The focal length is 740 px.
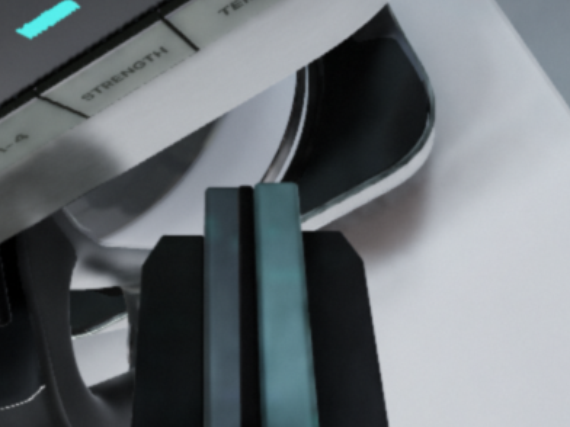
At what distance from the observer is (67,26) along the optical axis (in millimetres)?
70

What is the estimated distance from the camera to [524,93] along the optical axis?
0.334 metres

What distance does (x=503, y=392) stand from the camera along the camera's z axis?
32.8 centimetres

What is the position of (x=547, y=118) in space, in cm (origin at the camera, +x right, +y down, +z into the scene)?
(11.3, -4.1, 33.1)

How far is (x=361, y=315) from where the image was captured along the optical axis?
7.7cm

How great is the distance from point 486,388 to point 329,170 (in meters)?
0.120

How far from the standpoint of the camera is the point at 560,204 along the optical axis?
1.077 feet

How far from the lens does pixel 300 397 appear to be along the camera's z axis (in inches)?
2.60

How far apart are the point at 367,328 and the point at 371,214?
10.60 inches

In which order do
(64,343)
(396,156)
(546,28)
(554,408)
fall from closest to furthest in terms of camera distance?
(64,343)
(396,156)
(554,408)
(546,28)

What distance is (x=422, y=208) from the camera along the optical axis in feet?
1.111

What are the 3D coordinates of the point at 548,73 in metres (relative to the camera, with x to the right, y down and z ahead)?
(0.158, -0.085, 0.459)

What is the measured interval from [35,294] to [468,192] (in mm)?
226

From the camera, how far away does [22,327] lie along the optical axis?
15.9cm

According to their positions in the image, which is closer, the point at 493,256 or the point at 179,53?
the point at 179,53

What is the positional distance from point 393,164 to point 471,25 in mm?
91

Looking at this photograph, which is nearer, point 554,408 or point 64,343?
point 64,343

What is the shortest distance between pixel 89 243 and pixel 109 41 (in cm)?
12.0

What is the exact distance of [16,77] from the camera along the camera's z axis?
74 millimetres

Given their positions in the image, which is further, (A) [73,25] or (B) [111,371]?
(B) [111,371]

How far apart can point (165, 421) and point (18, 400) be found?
0.327 ft

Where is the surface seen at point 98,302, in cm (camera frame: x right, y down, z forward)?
(-8.1, 3.9, 31.3)

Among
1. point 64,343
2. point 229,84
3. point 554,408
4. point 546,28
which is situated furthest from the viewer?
point 546,28
